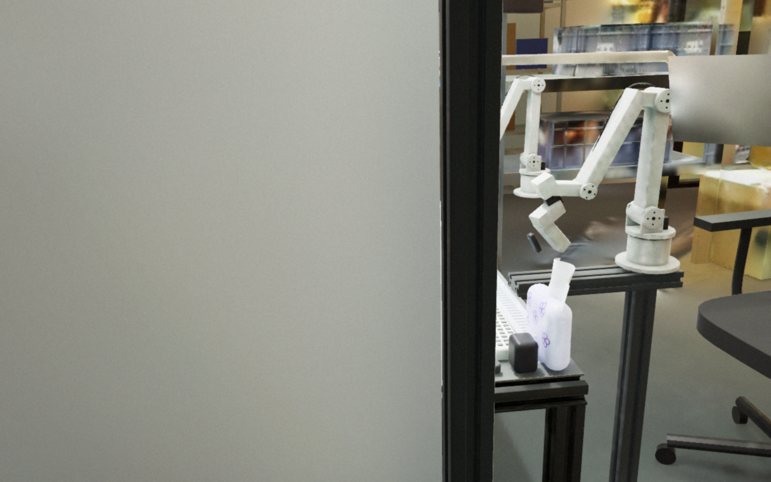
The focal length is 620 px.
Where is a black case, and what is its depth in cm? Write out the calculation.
Location: (523, 359)
Endpoints: (523, 332), (523, 374)
Span in the image = 374 - 332 = 42 px
Physical span ≈ 5.5 cm
Depth = focal length · physical span / span in the image = 620 · 5.5 / 42 = 81.2 cm
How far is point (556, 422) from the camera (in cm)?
80.6
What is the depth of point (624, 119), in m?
1.005
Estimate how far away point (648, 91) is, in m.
1.024
